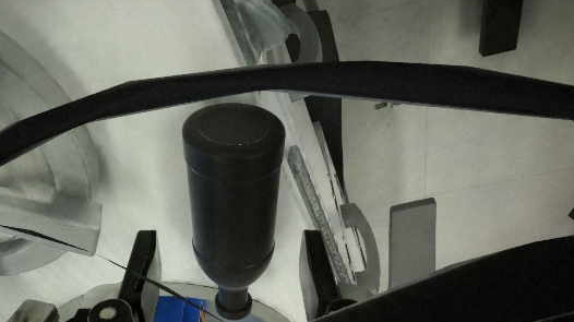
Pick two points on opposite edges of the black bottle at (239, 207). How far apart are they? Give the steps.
Actual size ≈ 3.2 cm
Endpoints: (189, 207), (276, 207)
Apparent size = 276 − 189 = 87 px
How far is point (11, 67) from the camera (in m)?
0.140
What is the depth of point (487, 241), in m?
1.553
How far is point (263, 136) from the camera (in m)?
0.147
